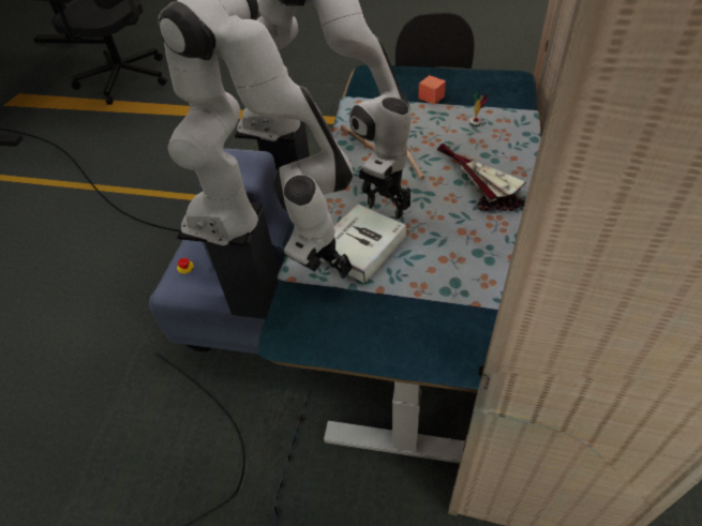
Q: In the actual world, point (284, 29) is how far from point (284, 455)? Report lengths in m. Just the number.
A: 1.41
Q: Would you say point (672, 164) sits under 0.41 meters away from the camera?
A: No.
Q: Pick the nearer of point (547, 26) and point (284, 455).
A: point (284, 455)
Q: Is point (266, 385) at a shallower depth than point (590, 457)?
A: No.
